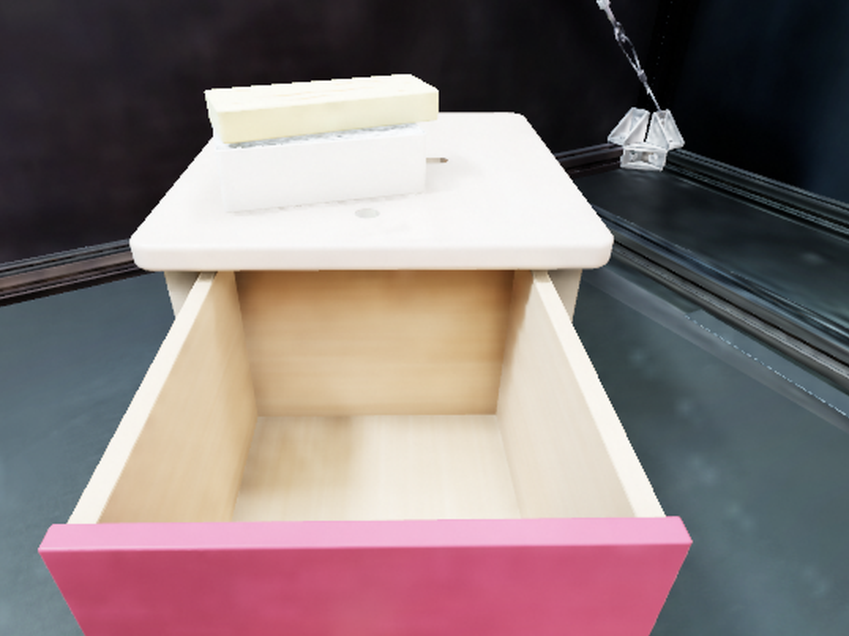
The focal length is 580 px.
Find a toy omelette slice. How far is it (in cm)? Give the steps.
Pixel: (352, 103)
Edges: (210, 117), (438, 98)
Size in pixels = sqrt((438 - 210)**2 + (117 - 98)**2) = 229 px
Physical size ~ 7.6 cm
Depth = focal length * physical size / size in pixels = 580 * 7.6 / 229 = 19.2 cm
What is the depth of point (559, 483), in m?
0.157
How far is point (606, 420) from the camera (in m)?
0.130
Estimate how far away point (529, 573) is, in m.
0.105
